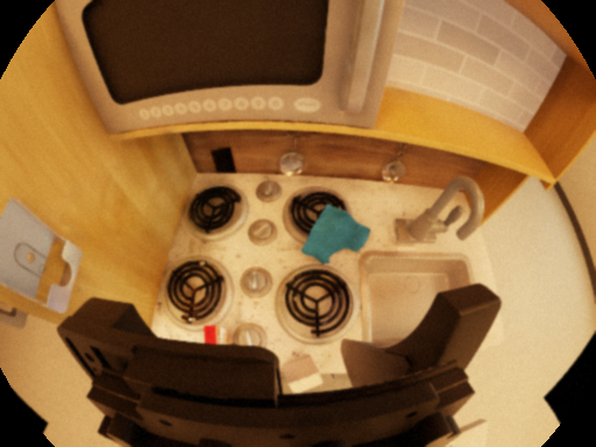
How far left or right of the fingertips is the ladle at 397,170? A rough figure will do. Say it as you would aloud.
right by twenty-four centimetres
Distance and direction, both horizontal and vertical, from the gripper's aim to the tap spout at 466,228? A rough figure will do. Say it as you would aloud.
right by twenty-four centimetres and up by four centimetres
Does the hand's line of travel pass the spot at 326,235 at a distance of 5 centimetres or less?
no
